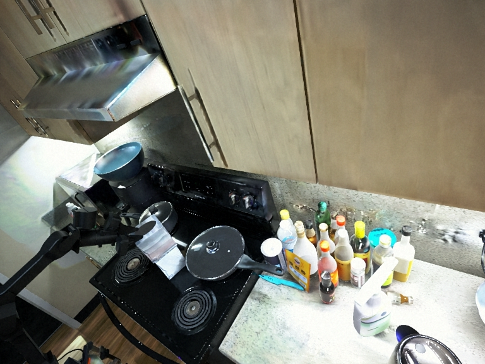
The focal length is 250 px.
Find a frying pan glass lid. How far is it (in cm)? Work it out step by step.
Location: (216, 244)
Edge pixels: (192, 275), (237, 230)
Size in the image = √((237 − 192)² + (275 − 230)²) = 64 px
Physical size ≈ 26.3 cm
Distance from the camera = focal length × physical size ÷ size in the image = 250 × 26.3 ÷ 64 = 102.7 cm
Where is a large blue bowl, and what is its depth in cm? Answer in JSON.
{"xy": [127, 154], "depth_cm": 153.8}
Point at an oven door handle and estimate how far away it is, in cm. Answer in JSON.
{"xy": [101, 299], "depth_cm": 122.9}
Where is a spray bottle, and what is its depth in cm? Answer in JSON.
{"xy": [366, 322], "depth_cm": 73.6}
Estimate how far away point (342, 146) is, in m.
0.458
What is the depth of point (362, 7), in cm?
31.4
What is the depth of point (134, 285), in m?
1.161
